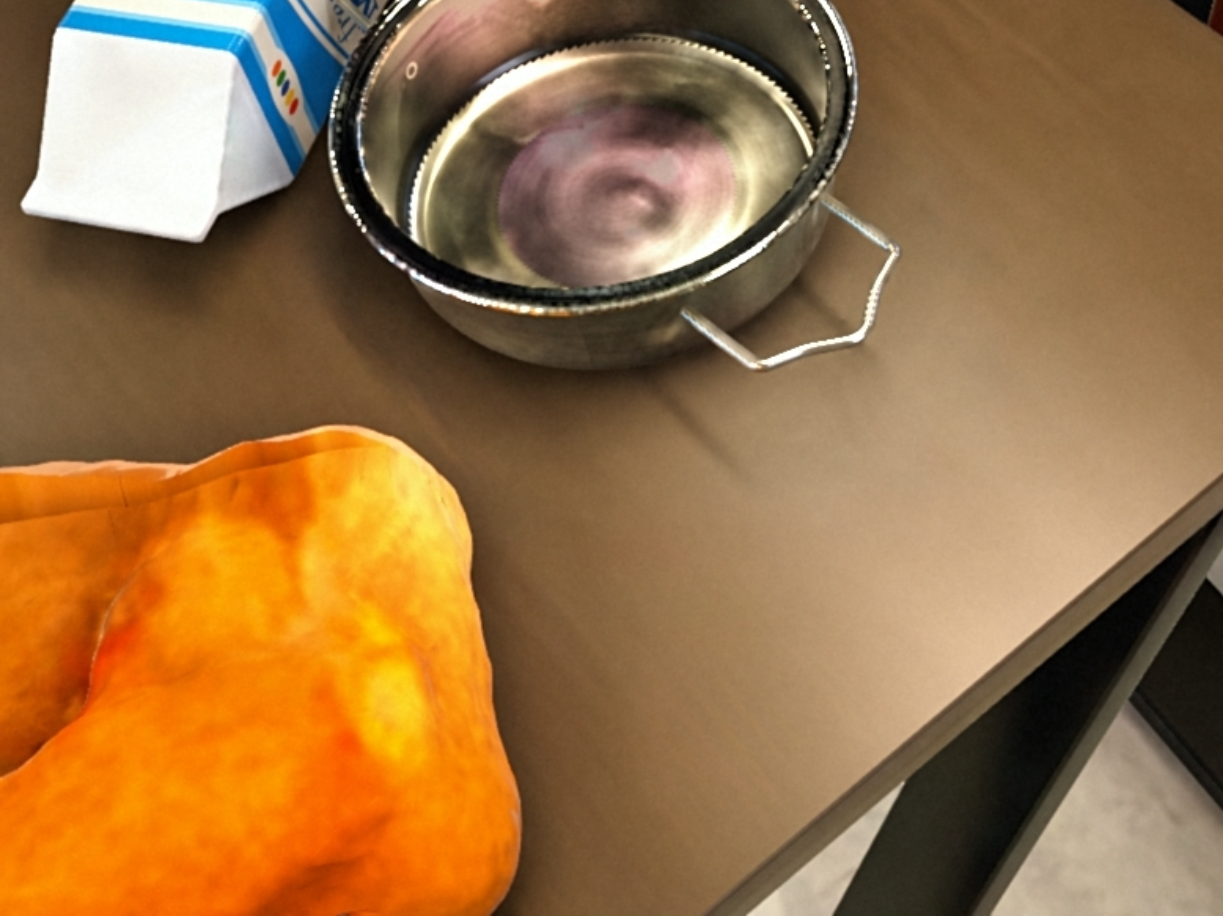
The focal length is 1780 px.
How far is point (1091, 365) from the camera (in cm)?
33.1
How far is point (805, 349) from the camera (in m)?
0.305
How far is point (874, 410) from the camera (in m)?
0.328
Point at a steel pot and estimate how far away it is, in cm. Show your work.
Pixel: (635, 216)
Edges: (328, 135), (848, 143)
Size in the image = √((848 − 328)² + (143 − 135)²) = 520 px
Real size ≈ 9.7 cm
Depth = focal length × real size ÷ size in the image = 1780 × 9.7 ÷ 520 = 33.2 cm
